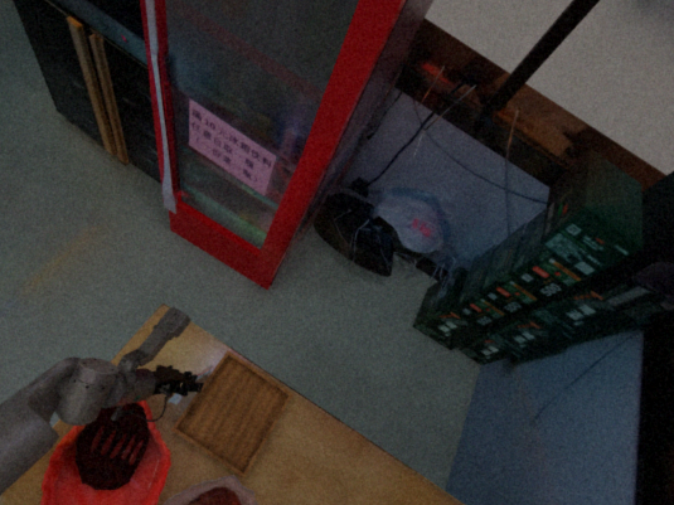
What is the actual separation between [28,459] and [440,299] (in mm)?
1669

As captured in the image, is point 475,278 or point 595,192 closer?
point 595,192

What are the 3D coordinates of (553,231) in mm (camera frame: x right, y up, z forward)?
(687, 69, 1271)

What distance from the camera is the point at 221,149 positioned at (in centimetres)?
123.5

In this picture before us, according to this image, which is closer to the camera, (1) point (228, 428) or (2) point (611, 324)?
(1) point (228, 428)

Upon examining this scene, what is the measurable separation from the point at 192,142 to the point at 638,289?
58.94 inches

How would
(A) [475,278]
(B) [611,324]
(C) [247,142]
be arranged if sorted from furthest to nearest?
(A) [475,278]
(B) [611,324]
(C) [247,142]

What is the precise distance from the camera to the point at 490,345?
6.350ft

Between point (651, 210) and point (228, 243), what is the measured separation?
1.50 m

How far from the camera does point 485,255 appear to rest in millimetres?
1849

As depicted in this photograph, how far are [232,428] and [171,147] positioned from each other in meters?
0.90

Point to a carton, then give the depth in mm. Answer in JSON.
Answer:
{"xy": [434, 314], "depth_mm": 1911}

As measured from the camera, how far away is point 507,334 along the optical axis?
175.1cm

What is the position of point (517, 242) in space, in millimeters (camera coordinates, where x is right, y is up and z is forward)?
(722, 42, 1608)

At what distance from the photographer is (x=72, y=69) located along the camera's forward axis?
1572mm

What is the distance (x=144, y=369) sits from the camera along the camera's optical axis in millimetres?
740

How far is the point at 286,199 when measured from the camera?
120.2cm

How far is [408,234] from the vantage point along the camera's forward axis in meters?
1.83
